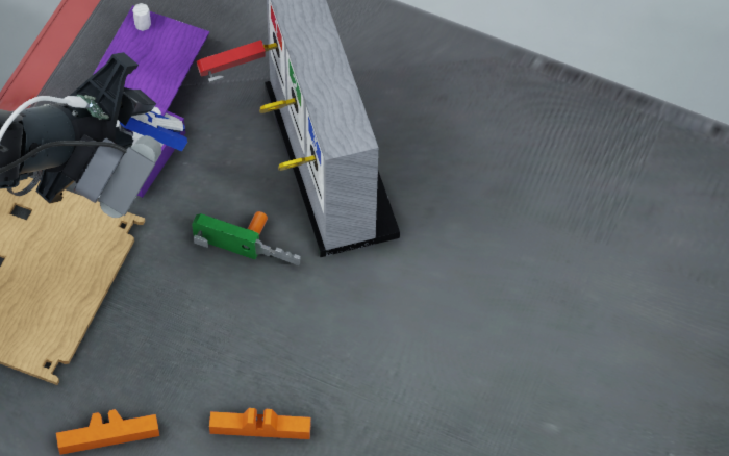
Estimate the distance between the camera and the green block near (203, 224). In feet, please. 6.9 feet.
What's the camera's distance to the grey rectangular block near (335, 104) in feet? 6.5 feet.
How far is the grey rectangular block near (335, 104) located from the green block near (203, 224) in feet? 0.7 feet.
